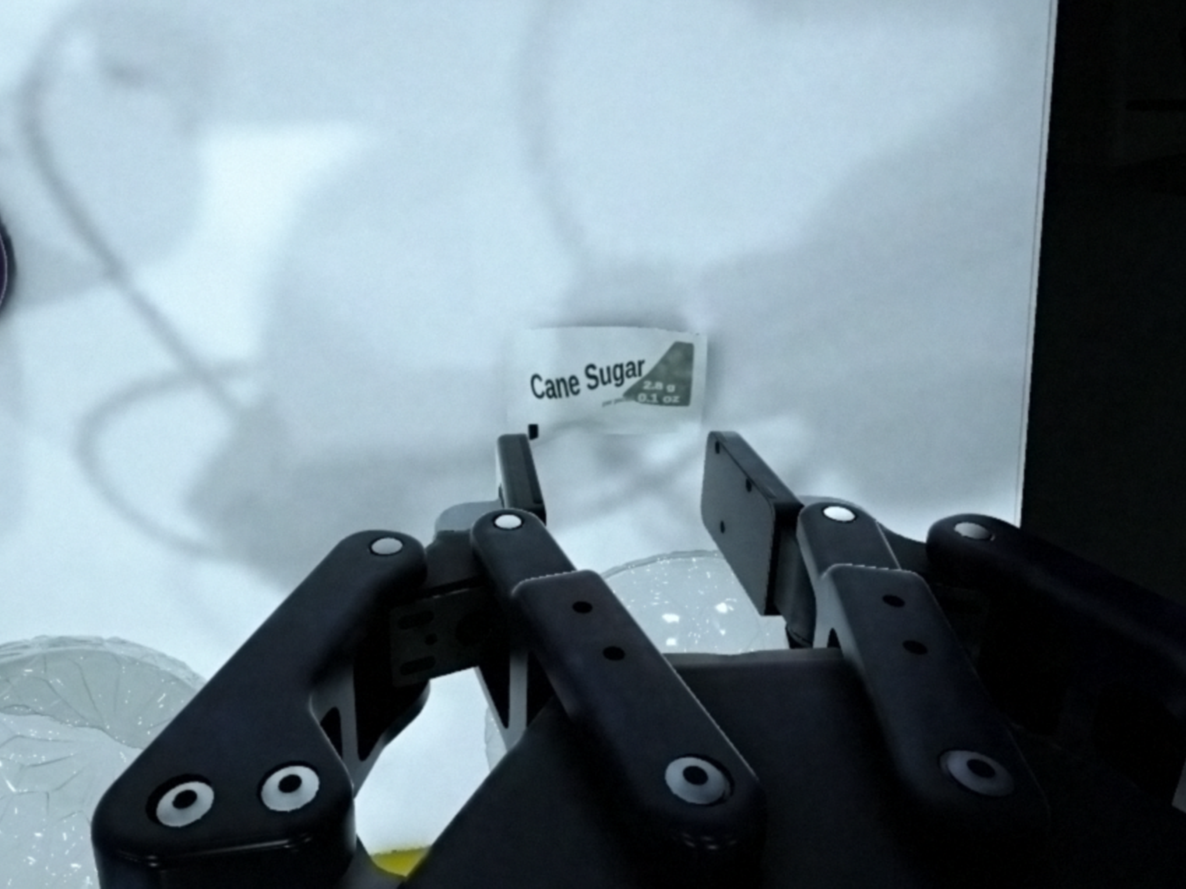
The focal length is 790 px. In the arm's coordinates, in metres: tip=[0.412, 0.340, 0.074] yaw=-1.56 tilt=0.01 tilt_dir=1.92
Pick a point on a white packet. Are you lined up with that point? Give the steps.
White packet: pixel (647, 385)
Where the gripper would land: (586, 404)
Offset right in the image ≈ 0.016 m
Offset up in the image ≈ 0.007 m
Image right, in the arm's axes = (cos(yaw), sin(yaw)) = (cos(-1.56), sin(-1.56)) = (0.011, -1.000)
Image up, in the arm's axes = (-sin(yaw), cos(yaw)) = (1.000, 0.011)
Move = offset right × image right + offset up × image up = 0.016 × (0.011, -1.000) + 0.007 × (1.000, 0.011) = (0.007, -0.016) m
Goal = tip + move = (0.412, 0.340) + (0.007, -0.016) = (0.419, 0.324) m
Distance to move = √(0.007² + (-0.016)²) = 0.017 m
Lined up (within 0.02 m)? 0.017 < 0.02, so yes
